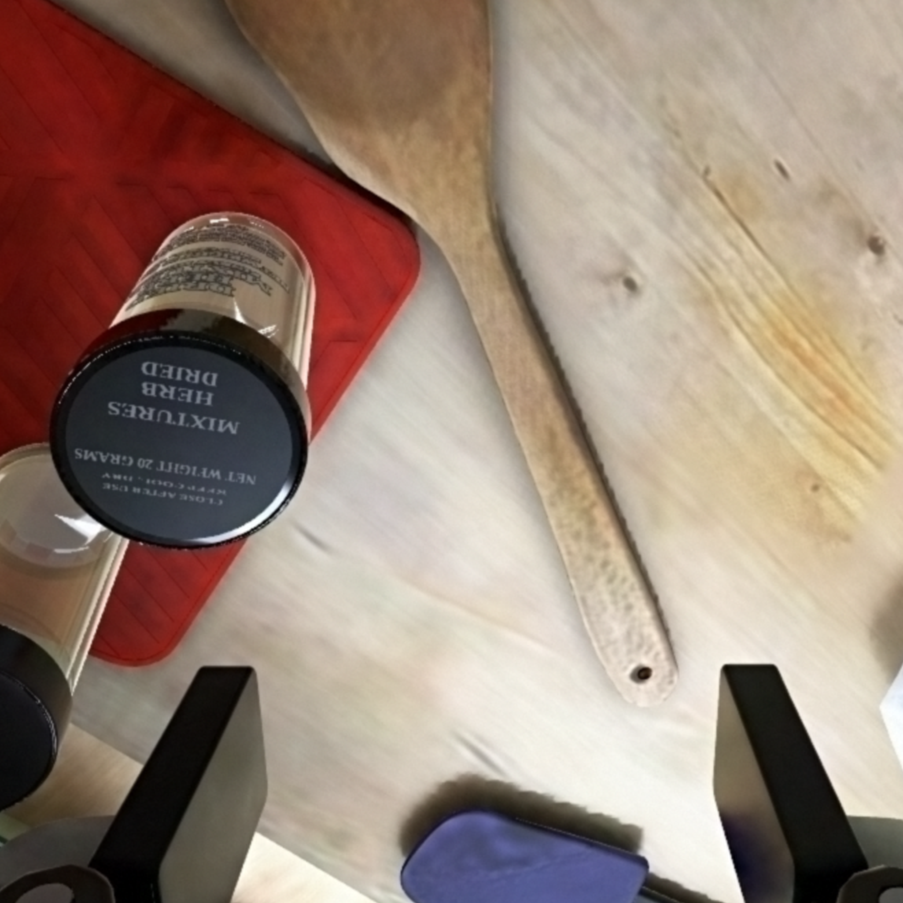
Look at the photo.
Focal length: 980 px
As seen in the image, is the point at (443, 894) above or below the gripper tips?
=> In the image, the point at (443, 894) is below the gripper tips.
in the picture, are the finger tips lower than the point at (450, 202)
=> Yes.
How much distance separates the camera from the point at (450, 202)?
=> Estimated at 29.1 centimeters.
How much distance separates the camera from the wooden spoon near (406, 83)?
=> Estimated at 27.6 centimeters.
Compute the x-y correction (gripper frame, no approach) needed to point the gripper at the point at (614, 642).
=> It's 3.9 centimeters right and 11.5 centimeters down.
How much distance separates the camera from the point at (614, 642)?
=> Estimated at 37.4 centimeters.
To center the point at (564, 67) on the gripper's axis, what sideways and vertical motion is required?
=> Move 1.6 centimeters right and 9.1 centimeters up.
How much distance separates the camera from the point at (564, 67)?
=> Estimated at 28.8 centimeters.
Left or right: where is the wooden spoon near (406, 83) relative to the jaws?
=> Left!
